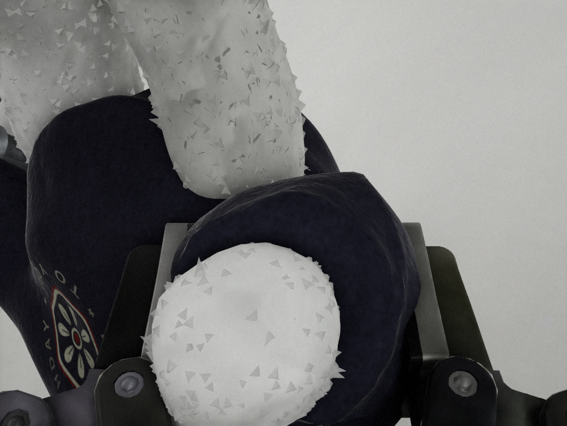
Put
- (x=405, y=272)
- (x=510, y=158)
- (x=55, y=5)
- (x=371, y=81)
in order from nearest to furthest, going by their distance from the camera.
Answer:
1. (x=405, y=272)
2. (x=55, y=5)
3. (x=510, y=158)
4. (x=371, y=81)

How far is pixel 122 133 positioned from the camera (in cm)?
17.0

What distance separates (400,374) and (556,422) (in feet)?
0.10

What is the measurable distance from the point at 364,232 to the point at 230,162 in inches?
1.95

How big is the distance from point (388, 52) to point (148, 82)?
0.594ft

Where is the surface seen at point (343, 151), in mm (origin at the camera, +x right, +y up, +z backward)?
(29, 30, -310)

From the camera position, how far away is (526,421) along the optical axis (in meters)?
0.11

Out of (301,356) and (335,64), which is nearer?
(301,356)

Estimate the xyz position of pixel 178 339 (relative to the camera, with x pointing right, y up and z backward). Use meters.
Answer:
(-0.016, -0.020, -0.099)

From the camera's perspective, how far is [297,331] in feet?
0.32

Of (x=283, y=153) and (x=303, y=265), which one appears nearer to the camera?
(x=303, y=265)

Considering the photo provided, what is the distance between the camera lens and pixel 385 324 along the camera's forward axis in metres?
0.11

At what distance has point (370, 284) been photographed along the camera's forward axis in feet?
0.37

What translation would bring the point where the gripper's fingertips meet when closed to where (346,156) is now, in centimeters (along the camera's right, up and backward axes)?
(2.8, 3.5, -15.5)

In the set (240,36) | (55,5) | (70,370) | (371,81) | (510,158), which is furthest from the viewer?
(371,81)

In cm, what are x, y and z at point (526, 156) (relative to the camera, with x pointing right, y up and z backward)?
(10.1, 2.4, -26.6)

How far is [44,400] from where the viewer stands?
0.11 meters

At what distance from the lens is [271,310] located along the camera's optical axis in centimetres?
9.7

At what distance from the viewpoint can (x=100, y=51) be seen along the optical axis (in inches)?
7.31

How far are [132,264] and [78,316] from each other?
0.06 m

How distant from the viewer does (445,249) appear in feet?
0.47

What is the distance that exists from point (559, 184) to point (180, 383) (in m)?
0.21

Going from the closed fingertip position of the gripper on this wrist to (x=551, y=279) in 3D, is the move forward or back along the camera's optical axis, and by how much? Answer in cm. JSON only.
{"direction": "forward", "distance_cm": 9.7}

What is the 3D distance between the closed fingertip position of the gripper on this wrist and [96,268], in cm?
5.5

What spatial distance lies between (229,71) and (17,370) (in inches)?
12.13

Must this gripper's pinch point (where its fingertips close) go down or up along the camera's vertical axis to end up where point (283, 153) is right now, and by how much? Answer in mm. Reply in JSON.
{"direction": "up", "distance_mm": 22}

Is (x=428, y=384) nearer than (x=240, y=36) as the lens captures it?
Yes
